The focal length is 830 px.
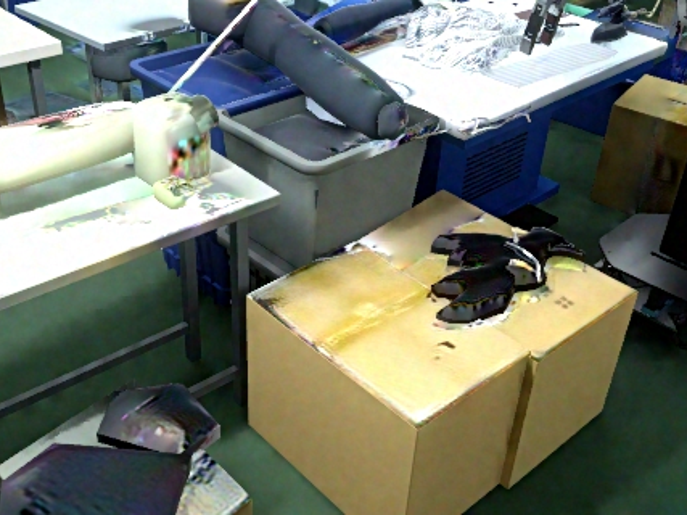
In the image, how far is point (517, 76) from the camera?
281.1cm

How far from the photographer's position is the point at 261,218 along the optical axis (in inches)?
99.38

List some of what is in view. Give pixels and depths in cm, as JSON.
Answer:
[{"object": "carton", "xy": [438, 401], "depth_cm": 191.6}, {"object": "grey fabric roll", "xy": [324, 84], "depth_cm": 236.6}, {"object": "white striped fabric strip", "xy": [520, 76], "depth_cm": 281.3}, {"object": "cardboard box", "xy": [581, 308], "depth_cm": 226.7}]

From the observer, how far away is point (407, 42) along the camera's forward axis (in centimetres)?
300.3

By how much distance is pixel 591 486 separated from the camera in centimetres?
234.8

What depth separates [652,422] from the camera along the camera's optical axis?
8.462ft

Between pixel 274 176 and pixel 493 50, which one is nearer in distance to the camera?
pixel 274 176

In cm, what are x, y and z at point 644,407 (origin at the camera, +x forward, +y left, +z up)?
(263.3, -95.5, -47.7)

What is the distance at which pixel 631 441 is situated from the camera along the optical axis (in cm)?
250.5

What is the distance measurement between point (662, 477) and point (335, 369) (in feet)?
3.530

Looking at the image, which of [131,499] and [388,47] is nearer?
[131,499]

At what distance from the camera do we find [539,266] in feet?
7.658

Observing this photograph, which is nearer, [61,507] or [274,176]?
[61,507]

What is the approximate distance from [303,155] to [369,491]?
0.949m

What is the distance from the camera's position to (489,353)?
6.796 ft

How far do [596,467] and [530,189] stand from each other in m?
1.566

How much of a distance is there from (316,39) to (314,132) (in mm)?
276

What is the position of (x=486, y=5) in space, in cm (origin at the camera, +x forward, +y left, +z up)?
(349.7, -60.3, 106.0)
